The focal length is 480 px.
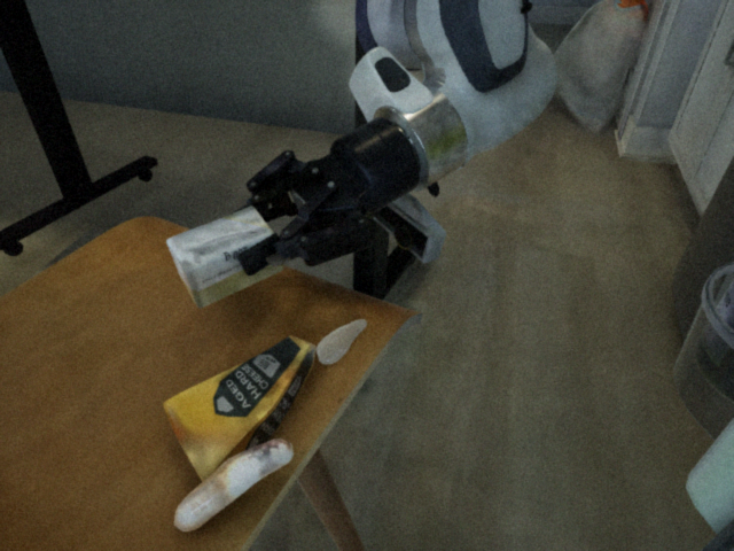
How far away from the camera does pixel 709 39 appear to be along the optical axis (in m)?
1.649

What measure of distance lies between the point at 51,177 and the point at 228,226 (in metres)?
1.886

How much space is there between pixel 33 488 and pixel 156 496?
0.284 feet

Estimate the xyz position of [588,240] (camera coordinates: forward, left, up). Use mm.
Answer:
(1544, -713, 112)

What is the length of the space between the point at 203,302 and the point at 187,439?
0.116m

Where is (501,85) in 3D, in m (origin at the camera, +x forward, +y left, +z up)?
(0.432, -0.121, 0.171)

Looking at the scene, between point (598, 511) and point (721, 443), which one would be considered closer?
point (721, 443)

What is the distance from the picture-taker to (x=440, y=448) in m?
0.980

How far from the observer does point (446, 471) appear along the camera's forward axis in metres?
0.942

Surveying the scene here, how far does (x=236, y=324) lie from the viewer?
0.426m

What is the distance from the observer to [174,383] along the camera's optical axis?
38.8 centimetres

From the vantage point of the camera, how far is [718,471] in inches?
10.81

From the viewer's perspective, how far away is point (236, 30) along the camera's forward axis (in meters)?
2.042

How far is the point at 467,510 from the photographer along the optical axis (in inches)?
34.79

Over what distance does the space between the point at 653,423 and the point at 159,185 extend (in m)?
1.741

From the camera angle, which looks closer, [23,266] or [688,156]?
[23,266]

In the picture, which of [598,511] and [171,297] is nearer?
[171,297]

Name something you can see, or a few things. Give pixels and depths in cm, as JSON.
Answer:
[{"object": "pale pack", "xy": [193, 253], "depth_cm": 37.8}]
